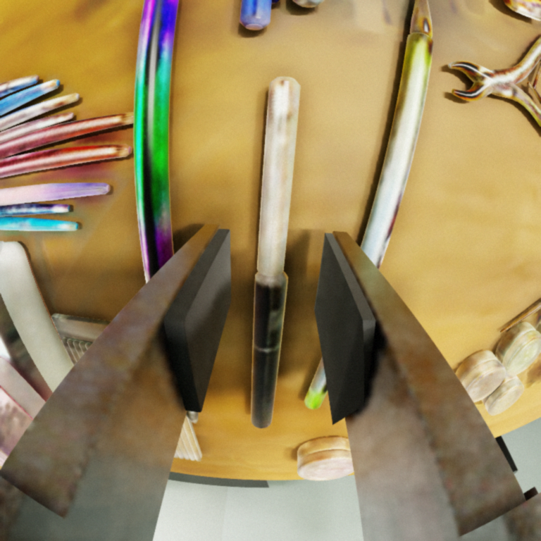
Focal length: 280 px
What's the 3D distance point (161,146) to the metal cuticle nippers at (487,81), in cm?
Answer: 10.5 cm
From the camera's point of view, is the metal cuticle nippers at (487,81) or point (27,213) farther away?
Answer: point (27,213)
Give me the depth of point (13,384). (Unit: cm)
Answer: 7.6 cm
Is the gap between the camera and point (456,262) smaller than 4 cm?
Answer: no
